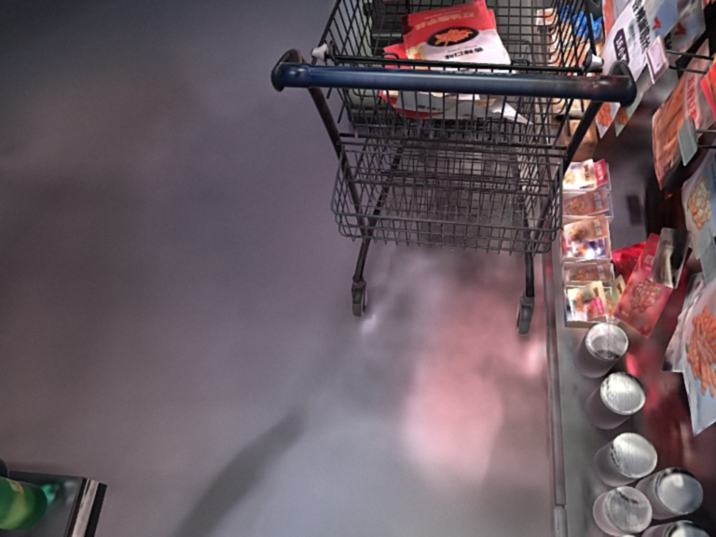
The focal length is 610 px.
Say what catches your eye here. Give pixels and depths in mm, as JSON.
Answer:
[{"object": "black wire shopping cart", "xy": [618, 83], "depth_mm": 748}, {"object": "snack packet", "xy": [673, 250], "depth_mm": 1187}, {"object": "cylindrical container", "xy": [667, 495], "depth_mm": 1188}]

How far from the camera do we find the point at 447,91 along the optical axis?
79.5 cm

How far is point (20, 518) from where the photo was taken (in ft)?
4.434

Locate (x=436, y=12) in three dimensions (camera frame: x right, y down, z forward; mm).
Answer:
(162, -527, 1246)

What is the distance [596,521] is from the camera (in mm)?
1304

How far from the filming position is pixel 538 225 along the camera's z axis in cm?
143.8

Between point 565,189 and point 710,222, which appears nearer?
point 710,222

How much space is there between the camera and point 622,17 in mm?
1437

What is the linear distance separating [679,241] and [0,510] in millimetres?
1494

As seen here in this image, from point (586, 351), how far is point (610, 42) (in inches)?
29.62

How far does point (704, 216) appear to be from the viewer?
3.656ft

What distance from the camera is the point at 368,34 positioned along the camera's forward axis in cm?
202.4

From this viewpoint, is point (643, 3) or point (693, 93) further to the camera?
point (643, 3)

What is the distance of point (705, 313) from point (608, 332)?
29.9cm

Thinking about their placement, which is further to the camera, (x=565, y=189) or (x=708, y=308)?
(x=565, y=189)

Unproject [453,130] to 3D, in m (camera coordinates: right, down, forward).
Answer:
(0.177, -0.254, 1.118)

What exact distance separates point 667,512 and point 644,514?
0.045 m

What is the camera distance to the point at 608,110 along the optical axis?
148.1cm
